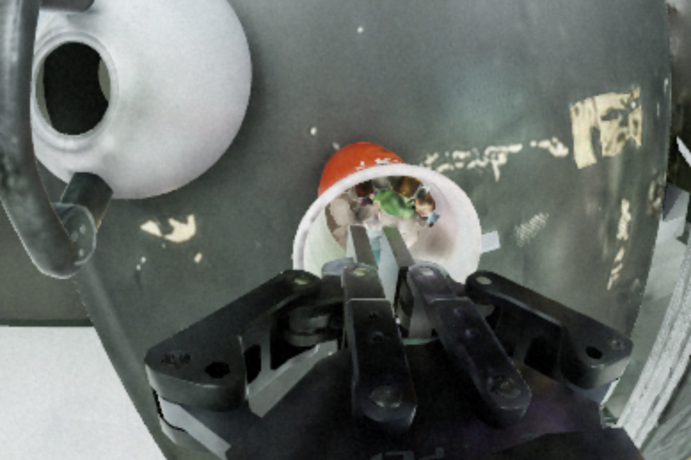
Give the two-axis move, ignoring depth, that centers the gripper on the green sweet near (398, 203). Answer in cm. right: 1.5 centimeters, up: 1.4 centimeters
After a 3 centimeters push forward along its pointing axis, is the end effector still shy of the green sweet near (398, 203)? nope
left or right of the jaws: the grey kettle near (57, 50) left
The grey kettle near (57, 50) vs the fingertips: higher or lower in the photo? higher
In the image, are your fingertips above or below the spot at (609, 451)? above
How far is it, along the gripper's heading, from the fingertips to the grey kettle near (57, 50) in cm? ~6.9 centimeters
